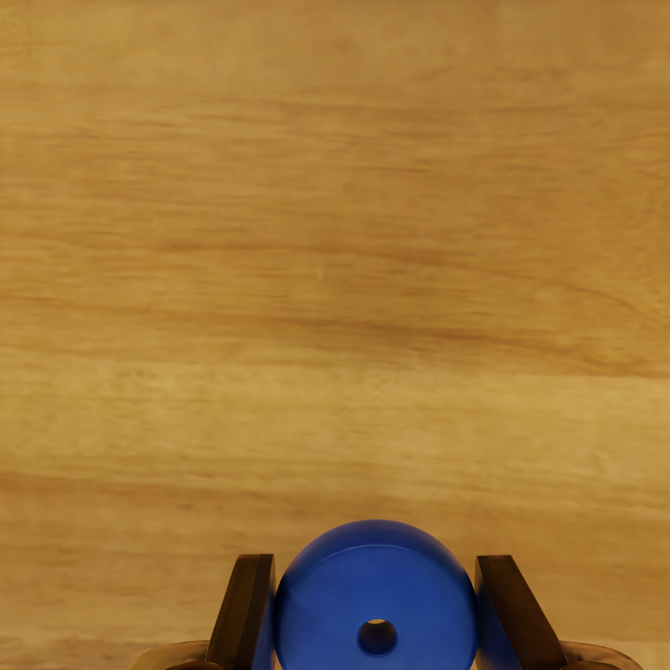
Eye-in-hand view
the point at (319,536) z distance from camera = 5.4 in
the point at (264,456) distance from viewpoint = 8.0 in
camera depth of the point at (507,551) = 8.1 in
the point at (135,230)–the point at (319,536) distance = 4.0 in
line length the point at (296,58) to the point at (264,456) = 4.2 in
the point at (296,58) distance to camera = 7.4 in
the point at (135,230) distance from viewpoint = 7.6 in
